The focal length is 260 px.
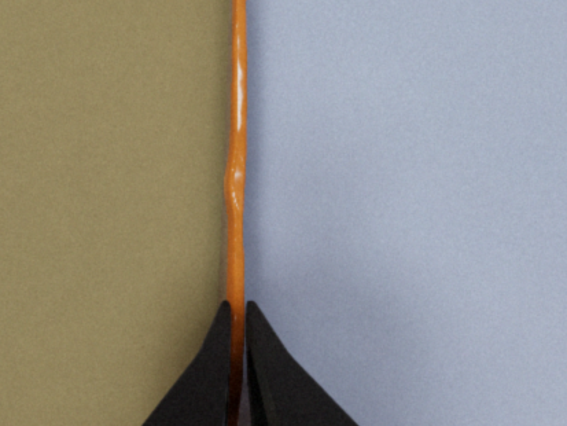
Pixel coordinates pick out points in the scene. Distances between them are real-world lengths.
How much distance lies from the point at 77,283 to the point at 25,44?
113 millimetres

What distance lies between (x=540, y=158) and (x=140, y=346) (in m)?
0.21

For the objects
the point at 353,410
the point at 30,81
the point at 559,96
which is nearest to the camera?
the point at 30,81

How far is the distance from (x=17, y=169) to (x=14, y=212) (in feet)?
0.06

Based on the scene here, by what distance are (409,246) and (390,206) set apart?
0.82 inches

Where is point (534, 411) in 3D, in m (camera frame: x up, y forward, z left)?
(-0.089, 0.155, -0.106)

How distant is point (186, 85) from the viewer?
112mm

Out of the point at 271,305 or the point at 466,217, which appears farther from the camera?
the point at 466,217

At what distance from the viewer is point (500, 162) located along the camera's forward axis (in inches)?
6.17

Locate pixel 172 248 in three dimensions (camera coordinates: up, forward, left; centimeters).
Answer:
(-1.6, 10.9, 5.2)

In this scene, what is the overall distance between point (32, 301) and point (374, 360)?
0.16 metres

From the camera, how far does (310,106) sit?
13.7 centimetres

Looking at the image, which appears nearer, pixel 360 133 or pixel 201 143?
pixel 201 143

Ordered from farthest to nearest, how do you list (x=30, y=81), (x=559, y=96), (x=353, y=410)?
(x=559, y=96) > (x=353, y=410) > (x=30, y=81)

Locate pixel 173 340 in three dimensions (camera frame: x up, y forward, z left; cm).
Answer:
(-5.5, 10.9, 5.1)

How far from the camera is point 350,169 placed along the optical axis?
14.0 cm

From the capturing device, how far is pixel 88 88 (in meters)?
0.10

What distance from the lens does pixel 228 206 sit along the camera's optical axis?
0.10 meters

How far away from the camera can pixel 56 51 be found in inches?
3.81

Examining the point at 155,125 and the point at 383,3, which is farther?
the point at 383,3

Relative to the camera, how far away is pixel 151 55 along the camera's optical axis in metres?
0.11

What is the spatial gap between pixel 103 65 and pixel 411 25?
0.15 metres

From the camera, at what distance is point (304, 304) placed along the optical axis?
13.3cm
